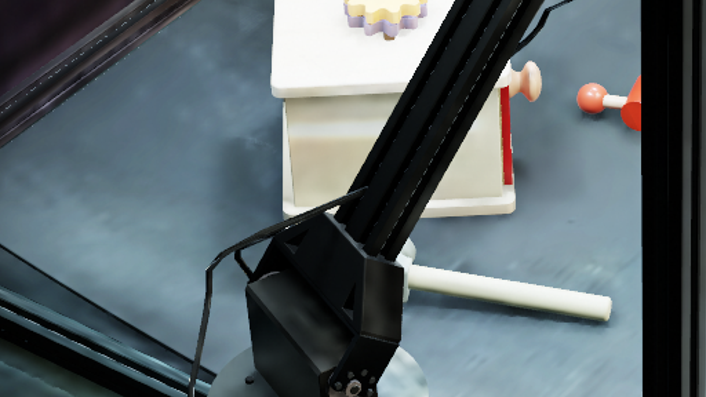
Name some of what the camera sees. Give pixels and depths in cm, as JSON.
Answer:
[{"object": "hammer", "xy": [486, 287], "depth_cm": 192.1}, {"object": "purple gear wheel", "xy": [396, 28], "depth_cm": 197.9}]

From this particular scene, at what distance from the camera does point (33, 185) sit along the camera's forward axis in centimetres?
206.5

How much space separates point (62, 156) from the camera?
6.853ft

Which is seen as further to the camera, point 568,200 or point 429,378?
point 568,200

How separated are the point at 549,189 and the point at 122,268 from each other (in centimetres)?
28.2

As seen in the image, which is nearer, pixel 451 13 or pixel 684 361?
pixel 684 361

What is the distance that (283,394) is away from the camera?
1.712m

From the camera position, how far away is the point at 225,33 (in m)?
2.194

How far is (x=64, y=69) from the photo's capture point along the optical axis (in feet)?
7.012

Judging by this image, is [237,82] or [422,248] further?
[237,82]

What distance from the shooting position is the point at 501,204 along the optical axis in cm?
200.3

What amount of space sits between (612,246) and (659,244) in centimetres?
71.0

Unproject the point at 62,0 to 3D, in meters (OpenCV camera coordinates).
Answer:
(-0.199, -0.136, 2.140)

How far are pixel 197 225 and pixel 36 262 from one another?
0.352 ft

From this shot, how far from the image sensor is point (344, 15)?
200.5 cm

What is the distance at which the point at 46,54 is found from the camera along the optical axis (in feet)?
7.064

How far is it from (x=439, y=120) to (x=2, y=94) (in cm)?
57.6

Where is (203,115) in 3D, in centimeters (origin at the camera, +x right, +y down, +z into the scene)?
(-10.2, -5.7, 211.7)
